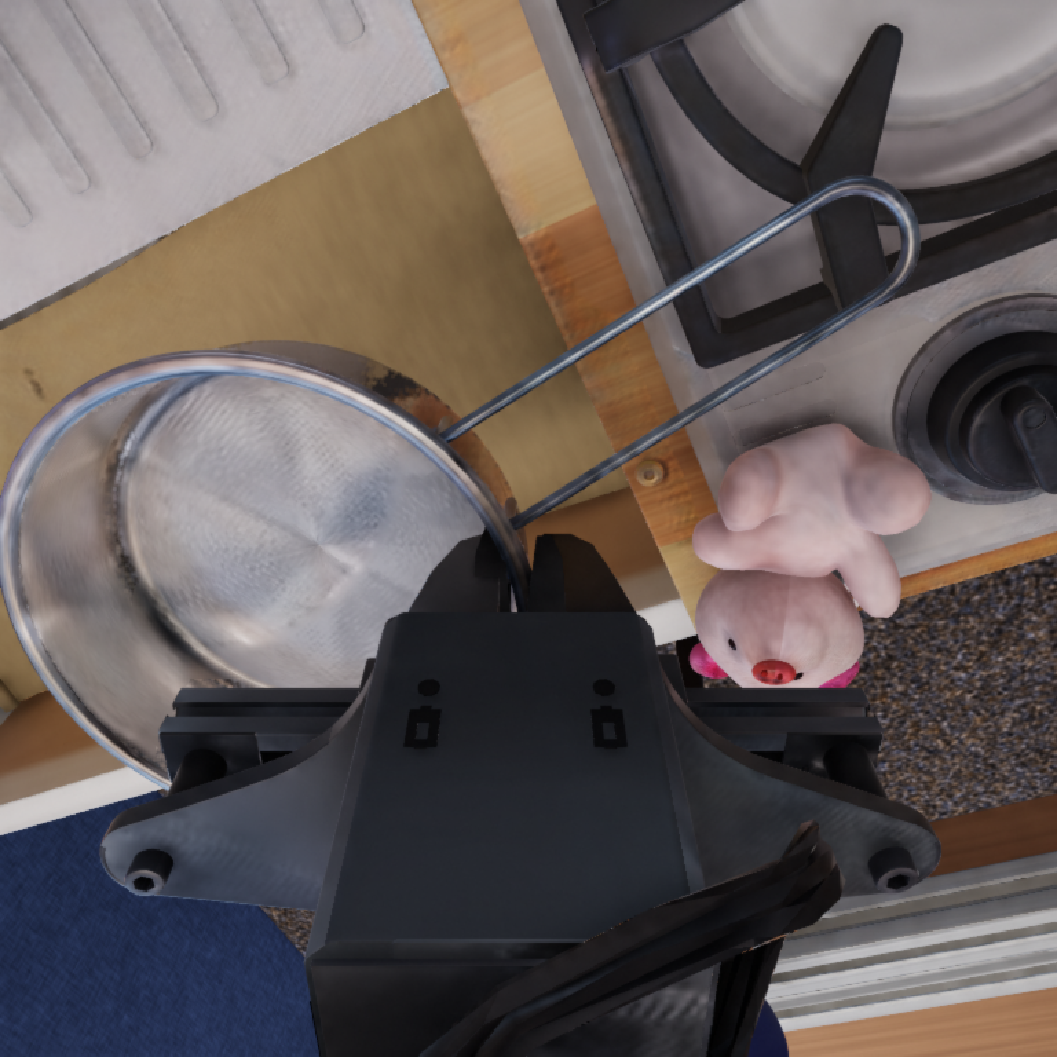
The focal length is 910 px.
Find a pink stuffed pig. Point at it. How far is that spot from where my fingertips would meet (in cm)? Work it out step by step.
Where the fingertips would meet: at (521, 581), depth ≈ 16.7 cm
Pink stuffed pig: at (814, 621), depth ≈ 20.0 cm
Forward = object depth − fingertip depth = 20.0 − 16.7 = 3.3 cm
Right of the fingertips ≈ 6.4 cm
Down from the fingertips ≈ 1.1 cm
Total distance = √(forward² + right² + down²) = √(3.3² + 6.4² + 1.1²) = 7.3 cm
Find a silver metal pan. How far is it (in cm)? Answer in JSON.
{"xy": [161, 479], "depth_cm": 18.1}
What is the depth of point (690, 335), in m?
0.19
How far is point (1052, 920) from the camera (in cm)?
27.6
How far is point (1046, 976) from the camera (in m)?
0.29
